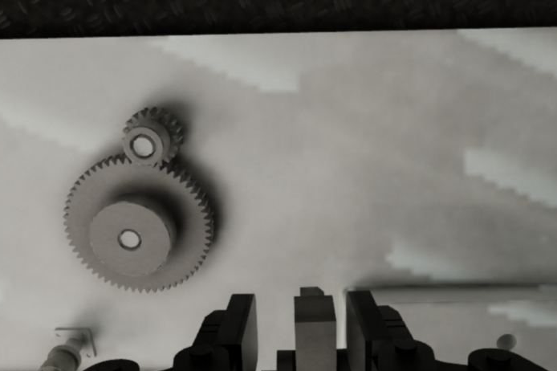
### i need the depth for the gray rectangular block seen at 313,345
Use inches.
6.2

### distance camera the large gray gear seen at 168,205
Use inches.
8.5

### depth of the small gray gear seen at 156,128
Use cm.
19.6

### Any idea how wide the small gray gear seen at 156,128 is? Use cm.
2.2

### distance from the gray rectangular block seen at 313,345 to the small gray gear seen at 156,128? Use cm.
10.2

